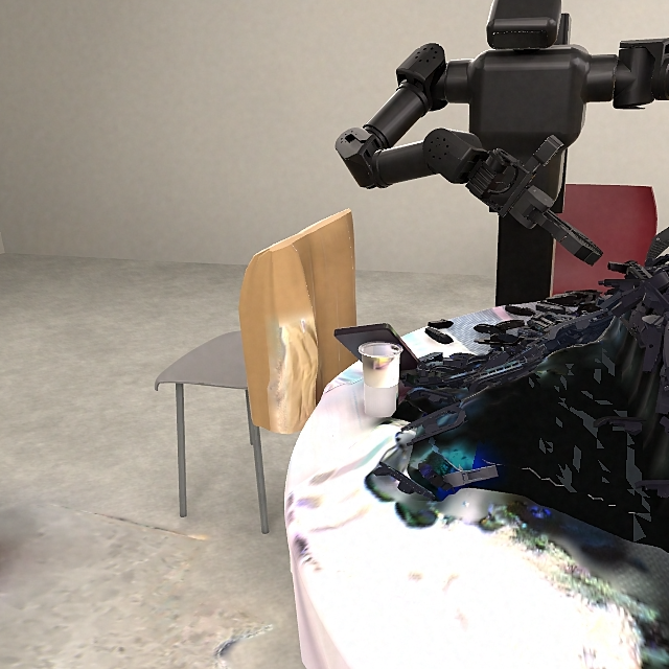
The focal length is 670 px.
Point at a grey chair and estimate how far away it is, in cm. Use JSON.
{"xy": [227, 364], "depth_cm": 201.3}
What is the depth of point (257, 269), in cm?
155.5
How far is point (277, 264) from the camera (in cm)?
152.9
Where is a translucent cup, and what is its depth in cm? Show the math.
Pixel: (387, 353)
Edge pixels: (380, 340), (380, 417)
Size in pixels = 417 - 340 = 77 px
Real size: about 9.7 cm
Depth = focal length * real size / size in pixels = 670 * 9.7 / 77 = 84.4 cm
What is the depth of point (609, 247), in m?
2.400
